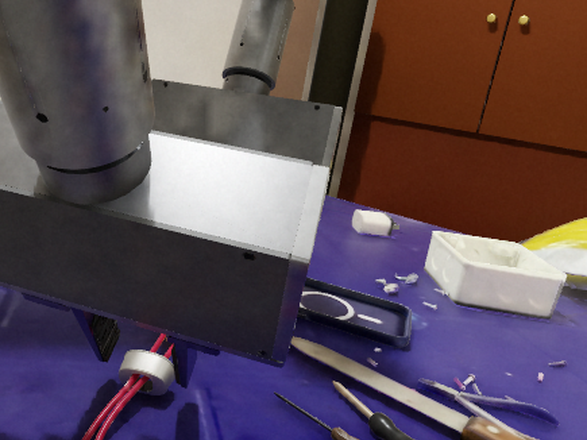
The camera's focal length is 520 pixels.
Given the white junction box at (524, 278) and the point at (111, 88), the farther one from the lens is the white junction box at (524, 278).
The point at (221, 356) lies at roughly 38cm from the camera.
The point at (447, 56) has a depth from the camera of 147cm.
Along the camera's viewing axis, the point at (204, 312) is 20cm out.
Comparing the point at (390, 122) and the point at (389, 273), the smaller distance from the camera belongs to the point at (389, 273).
The Euclidean distance from the point at (389, 273) to the white junction box at (524, 278) measures 13cm.
The distance between the lens and the point at (24, 365) is 32cm.
